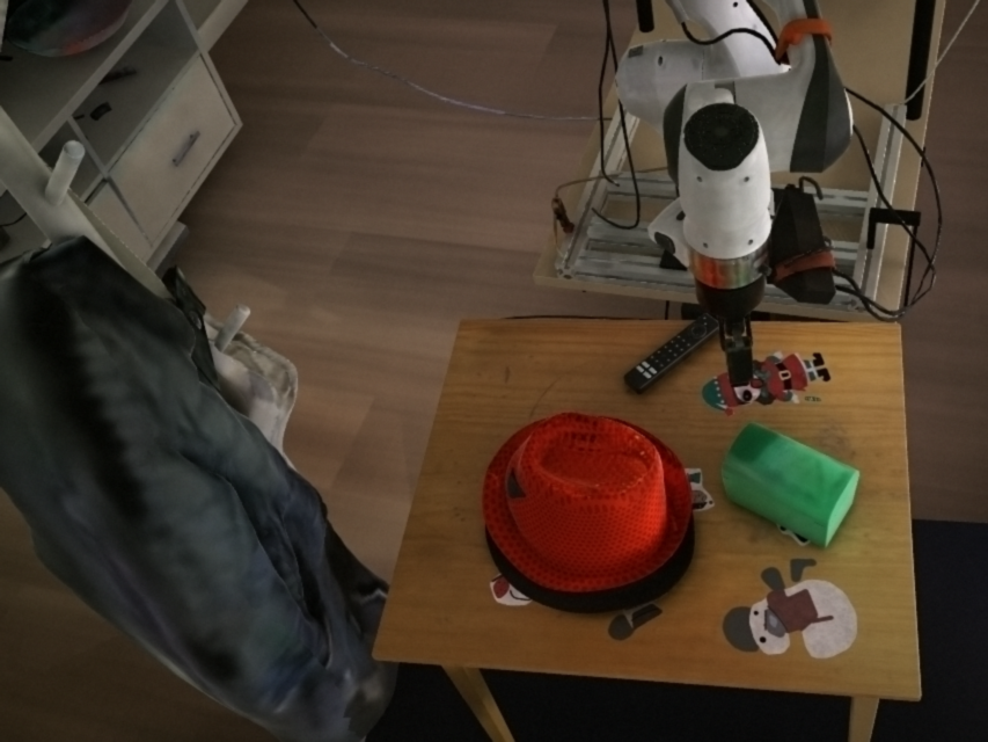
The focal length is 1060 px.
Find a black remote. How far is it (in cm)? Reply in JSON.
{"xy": [664, 354], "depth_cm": 138.9}
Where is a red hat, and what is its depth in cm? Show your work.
Pixel: (616, 523)
Opposite edges: (483, 488), (689, 520)
Span in pixels = √((689 − 483)² + (520 − 488)²) = 208 px
Actual span ≈ 24.3 cm
Distance = focal length × actual span ÷ span in pixels = 1060 × 24.3 ÷ 208 = 123.8 cm
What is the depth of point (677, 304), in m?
2.728
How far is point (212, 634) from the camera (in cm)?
114.2
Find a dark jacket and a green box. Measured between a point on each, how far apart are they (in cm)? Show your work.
Dark jacket: at (118, 395), depth ≈ 99.7 cm
Green box: at (806, 500), depth ≈ 115.7 cm
Difference in the image plane ≈ 68.7 cm
Depth difference = 115.7 − 99.7 = 16.0 cm
Total distance = √(difference in the image plane² + depth difference²) = √(68.7² + 16.0²) = 70.5 cm
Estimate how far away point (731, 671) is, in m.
1.133
